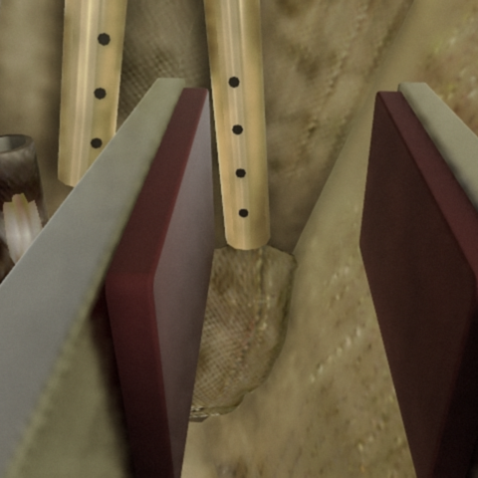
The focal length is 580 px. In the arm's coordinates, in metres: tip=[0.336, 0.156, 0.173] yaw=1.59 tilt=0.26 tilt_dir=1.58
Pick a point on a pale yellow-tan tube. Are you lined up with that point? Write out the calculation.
Pale yellow-tan tube: pixel (241, 172)
Going straight down, the gripper lands at: (185, 18)
Error right in the picture ≈ 0.012 m
Error up in the picture ≈ -0.042 m
Picture right, in the arm's axes = (cos(yaw), sin(yaw)) = (cos(1.59), sin(1.59)) = (-0.019, 1.000)
Picture up, in the arm's axes = (-sin(yaw), cos(yaw)) = (-1.000, -0.019)
Move = error right · picture right + error up · picture up = 0.012 · (-0.019, 1.000) + (-0.042) · (-1.000, -0.019) = (0.042, 0.013) m
Target = tip + move = (0.336, 0.156) + (0.042, 0.013) = (0.378, 0.169) m
Length of the move = √(0.042² + 0.013²) = 0.044 m
Lined up (within 0.02 m)? 0.044 ≥ 0.02, so no
